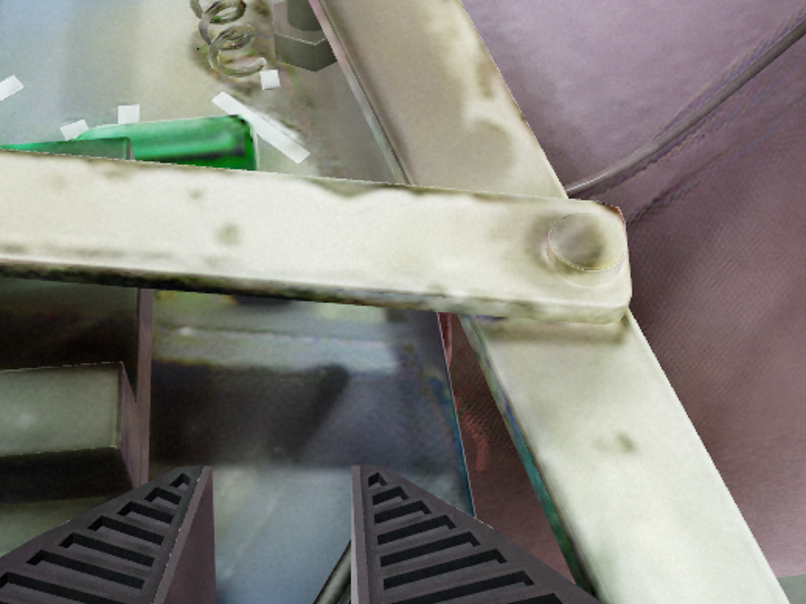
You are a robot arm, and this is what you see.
1. What would it take, sideways and vertically, for the arm to point at the spot at pixel 403,160?
1) right: 2 cm; up: 5 cm
2) right: 2 cm; down: 5 cm
1) right: 2 cm; up: 5 cm
2. Distance of the spot at pixel 39,183 from the lens?
1) 7 cm
2) 13 cm
2) 13 cm
3. Please report the up or down distance, in the wrist camera image, between the gripper's pointing line and the spot at pixel 39,183.
1) down: 5 cm
2) up: 5 cm
2) up: 5 cm
4. In which lateral direction, left or right, does the spot at pixel 39,183 sit relative to the gripper?
1) right
2) left
2) left
